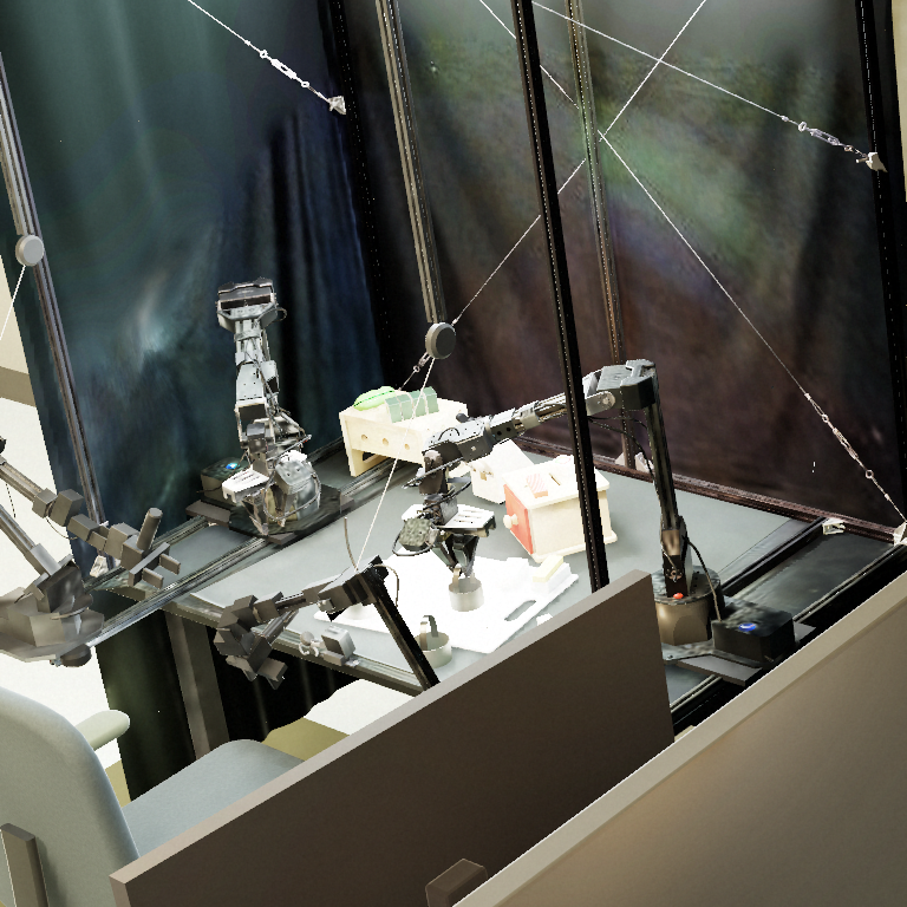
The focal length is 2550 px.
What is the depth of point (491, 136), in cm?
452.6
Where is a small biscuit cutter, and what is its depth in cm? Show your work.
Position in the image: (458, 589)
Opposite edges: (447, 590), (481, 583)
Span in pixels = sqrt((481 - 447)^2 + (590 - 583)^2) = 35 px
Physical span: about 5.5 cm
Distance = focal length * physical span / span in pixels = 2550 * 5.5 / 35 = 400.7 cm
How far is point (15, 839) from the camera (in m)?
3.69
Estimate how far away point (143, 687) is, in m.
4.68
